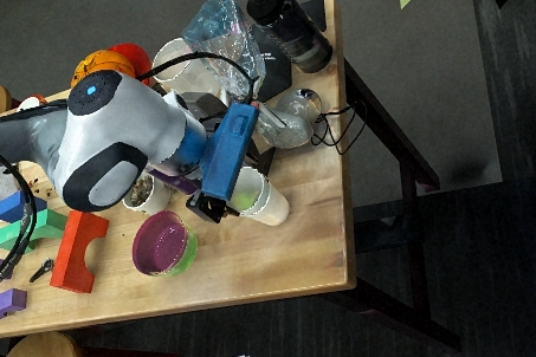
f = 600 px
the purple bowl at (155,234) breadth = 11.4 cm.
